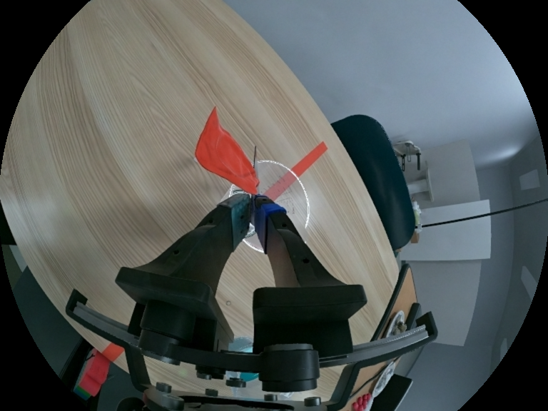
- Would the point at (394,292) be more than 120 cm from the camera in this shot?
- no
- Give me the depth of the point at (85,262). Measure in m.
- 0.137 m
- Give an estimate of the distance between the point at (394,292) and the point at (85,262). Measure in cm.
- 79.9 cm
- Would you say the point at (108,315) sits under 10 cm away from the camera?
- no
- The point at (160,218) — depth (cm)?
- 20.1 cm
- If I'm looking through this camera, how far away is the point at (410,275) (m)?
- 0.610 m
